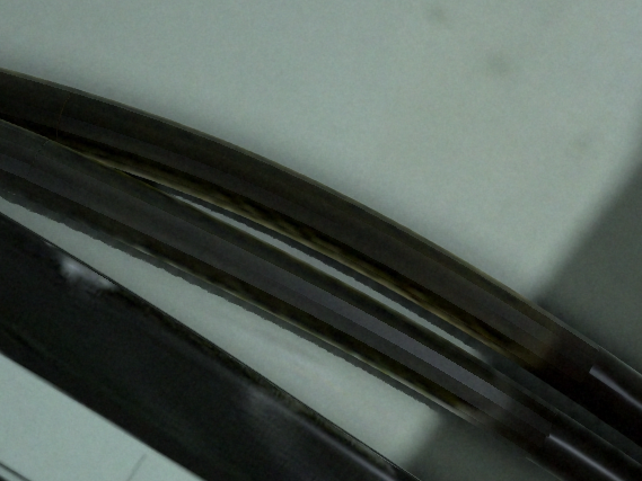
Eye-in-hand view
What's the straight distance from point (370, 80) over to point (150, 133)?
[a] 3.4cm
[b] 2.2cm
[a] 3.4cm
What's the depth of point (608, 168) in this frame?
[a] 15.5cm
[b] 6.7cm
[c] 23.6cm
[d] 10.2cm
[a] 15.5cm
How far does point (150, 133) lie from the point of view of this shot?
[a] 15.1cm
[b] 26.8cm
[a] 15.1cm
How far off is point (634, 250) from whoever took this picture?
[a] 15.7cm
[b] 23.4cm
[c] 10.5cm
[a] 15.7cm
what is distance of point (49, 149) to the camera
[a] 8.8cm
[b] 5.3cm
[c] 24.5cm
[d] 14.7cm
[d] 14.7cm
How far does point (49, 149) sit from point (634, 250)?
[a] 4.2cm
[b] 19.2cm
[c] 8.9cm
[c] 8.9cm
